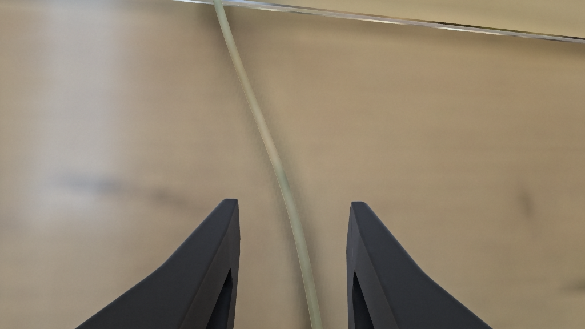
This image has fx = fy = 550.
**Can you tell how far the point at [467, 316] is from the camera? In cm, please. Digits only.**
7.1

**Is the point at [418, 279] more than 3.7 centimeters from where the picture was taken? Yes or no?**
yes

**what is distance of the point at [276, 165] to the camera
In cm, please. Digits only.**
16.7

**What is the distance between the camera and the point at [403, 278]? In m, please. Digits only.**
0.081

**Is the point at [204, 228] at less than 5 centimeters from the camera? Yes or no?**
no

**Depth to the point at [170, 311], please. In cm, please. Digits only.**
7.0

